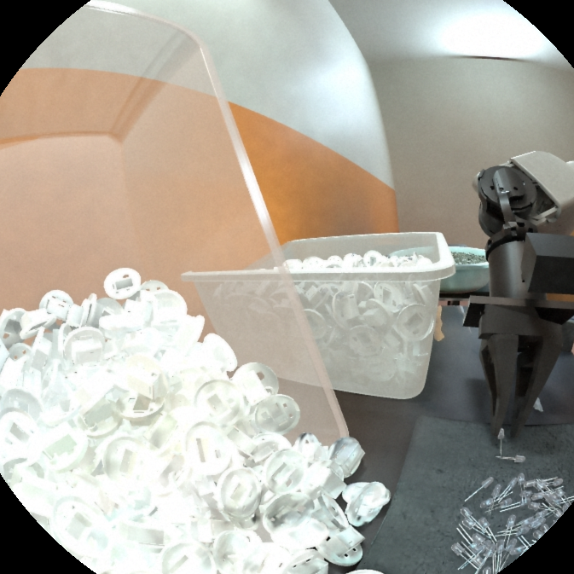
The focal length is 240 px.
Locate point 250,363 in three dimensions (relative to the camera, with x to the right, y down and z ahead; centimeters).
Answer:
(-2.6, 5.3, 16.1)

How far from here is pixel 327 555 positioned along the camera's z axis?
69 millimetres

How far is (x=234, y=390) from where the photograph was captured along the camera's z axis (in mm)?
147

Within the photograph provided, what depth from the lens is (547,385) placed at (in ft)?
0.451

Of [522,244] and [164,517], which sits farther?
[522,244]

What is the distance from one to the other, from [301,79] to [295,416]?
0.813 m

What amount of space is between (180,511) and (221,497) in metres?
0.024

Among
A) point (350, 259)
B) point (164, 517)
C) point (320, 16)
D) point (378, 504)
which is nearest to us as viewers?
point (164, 517)

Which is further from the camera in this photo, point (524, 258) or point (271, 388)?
point (271, 388)

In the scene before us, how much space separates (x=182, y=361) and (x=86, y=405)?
7.4cm

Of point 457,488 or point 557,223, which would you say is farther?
point 557,223

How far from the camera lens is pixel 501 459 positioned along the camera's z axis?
94mm

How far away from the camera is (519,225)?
0.130 metres

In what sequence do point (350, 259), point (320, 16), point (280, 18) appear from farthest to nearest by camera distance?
point (320, 16), point (280, 18), point (350, 259)

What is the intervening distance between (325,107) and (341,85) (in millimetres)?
415

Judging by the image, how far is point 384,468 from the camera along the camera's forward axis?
0.140 m

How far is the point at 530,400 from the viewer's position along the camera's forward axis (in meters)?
0.095

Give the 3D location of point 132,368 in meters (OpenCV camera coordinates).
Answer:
(-0.096, 0.051, 0.124)

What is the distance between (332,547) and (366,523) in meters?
0.033

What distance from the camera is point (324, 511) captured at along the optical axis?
0.094m

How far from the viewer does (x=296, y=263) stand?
0.392 metres

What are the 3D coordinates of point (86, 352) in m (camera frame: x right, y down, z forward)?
(-0.129, 0.042, 0.114)

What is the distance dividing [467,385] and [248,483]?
9.23 inches
